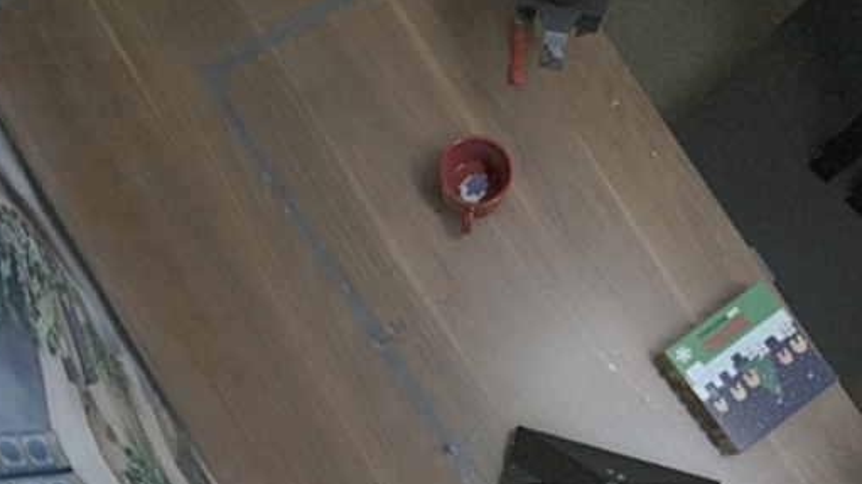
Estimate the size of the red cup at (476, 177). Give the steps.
True span: about 10.4 cm
Endpoints: (458, 140), (494, 211)
Span in pixels = sqrt((494 - 458)^2 + (211 - 140)^2) = 80 px
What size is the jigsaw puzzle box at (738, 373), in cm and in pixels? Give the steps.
True span: about 16.3 cm
Endpoints: (693, 408), (799, 329)
Span in pixels = sqrt((799 - 693)^2 + (408 - 329)^2) = 132 px
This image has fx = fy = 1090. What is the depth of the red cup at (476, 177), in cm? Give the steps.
Depth = focal length * true span / span in pixels = 1090 * 10.4 / 80 = 141.7 cm
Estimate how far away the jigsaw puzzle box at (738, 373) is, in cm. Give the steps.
Depth = focal length * true span / span in pixels = 1090 * 16.3 / 132 = 134.6 cm
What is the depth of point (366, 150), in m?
1.432
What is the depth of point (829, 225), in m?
2.085
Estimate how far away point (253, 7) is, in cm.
145.9
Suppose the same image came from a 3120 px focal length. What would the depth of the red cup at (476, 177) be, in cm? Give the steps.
Depth = focal length * true span / span in pixels = 3120 * 10.4 / 80 = 405.6 cm
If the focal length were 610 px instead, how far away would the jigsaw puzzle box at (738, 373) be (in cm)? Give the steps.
Depth = focal length * true span / span in pixels = 610 * 16.3 / 132 = 75.3 cm
